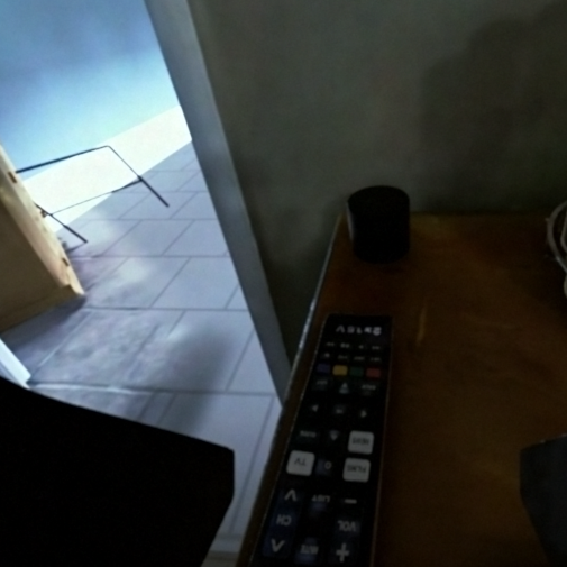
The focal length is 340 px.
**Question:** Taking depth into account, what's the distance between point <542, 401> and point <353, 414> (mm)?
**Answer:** 105

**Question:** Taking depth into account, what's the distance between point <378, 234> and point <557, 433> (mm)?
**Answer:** 164

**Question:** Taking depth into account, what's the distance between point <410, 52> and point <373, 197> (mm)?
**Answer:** 136

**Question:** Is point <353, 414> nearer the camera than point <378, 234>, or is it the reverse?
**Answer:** point <353, 414>

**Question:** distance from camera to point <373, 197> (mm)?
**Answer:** 278

